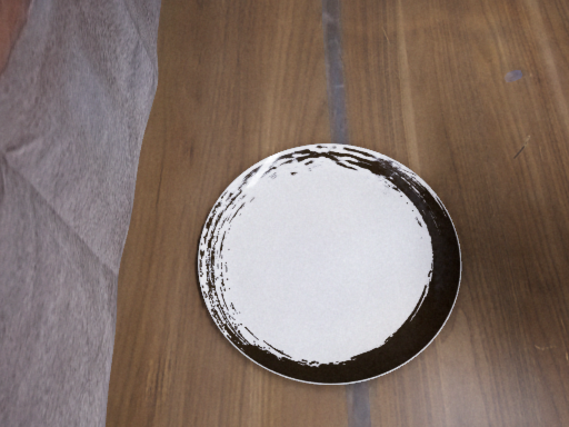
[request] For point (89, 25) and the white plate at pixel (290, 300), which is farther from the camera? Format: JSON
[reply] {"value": "white plate at pixel (290, 300)"}
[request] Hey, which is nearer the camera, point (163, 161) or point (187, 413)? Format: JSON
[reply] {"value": "point (187, 413)"}
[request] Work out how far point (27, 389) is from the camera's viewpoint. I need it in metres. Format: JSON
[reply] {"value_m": 0.338}
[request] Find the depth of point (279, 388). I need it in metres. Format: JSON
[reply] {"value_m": 0.513}
